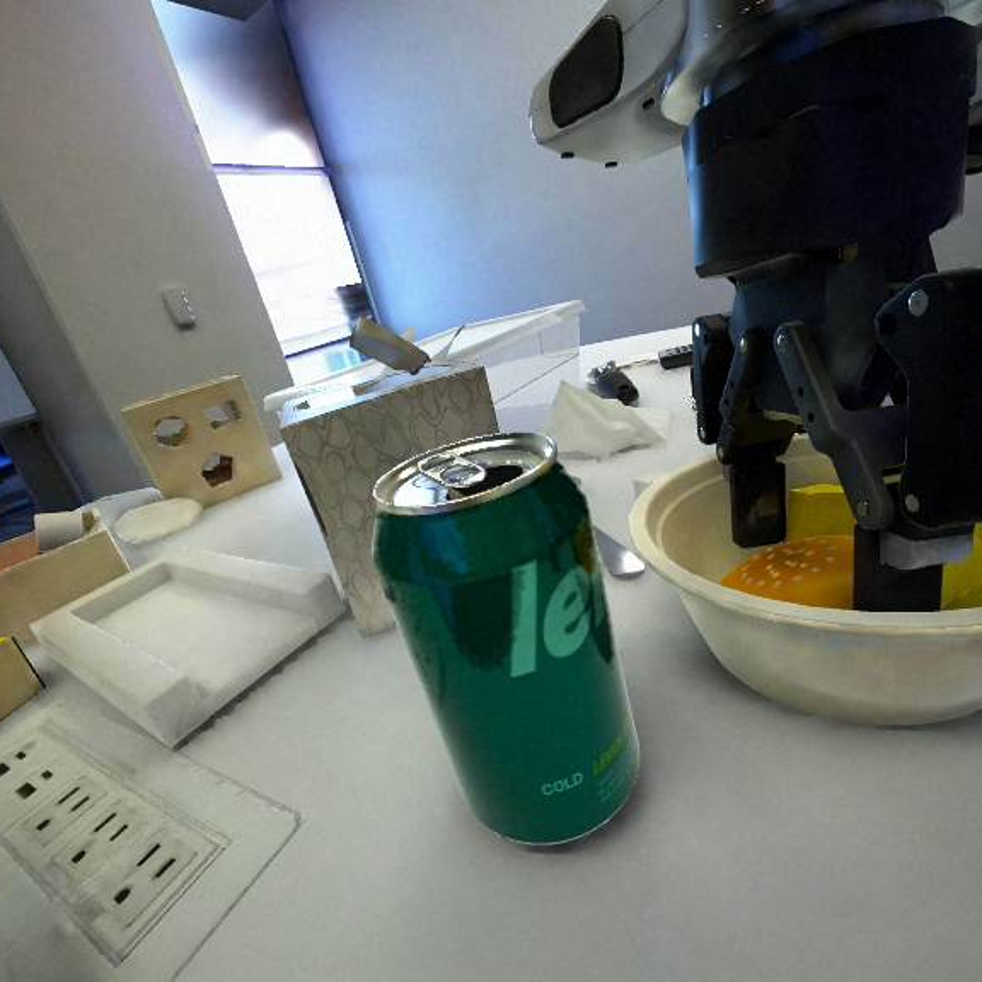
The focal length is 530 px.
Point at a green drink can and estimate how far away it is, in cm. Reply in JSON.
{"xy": [493, 514], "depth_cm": 12.8}
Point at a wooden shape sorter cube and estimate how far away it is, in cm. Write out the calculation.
Location: (246, 450)
Edge pixels: (180, 390), (224, 501)
Size in the image = √((224 − 180)² + (501 − 390)²) = 119 px
Physical size ≈ 14.3 cm
Distance = focal length × physical size ÷ size in the image = 530 × 14.3 ÷ 119 = 63.7 cm
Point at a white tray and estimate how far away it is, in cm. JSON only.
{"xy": [135, 640], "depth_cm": 35.4}
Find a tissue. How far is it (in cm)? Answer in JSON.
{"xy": [387, 353], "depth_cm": 29.8}
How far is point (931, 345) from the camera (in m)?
0.12
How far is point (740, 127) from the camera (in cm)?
15.0
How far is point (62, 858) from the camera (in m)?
0.21
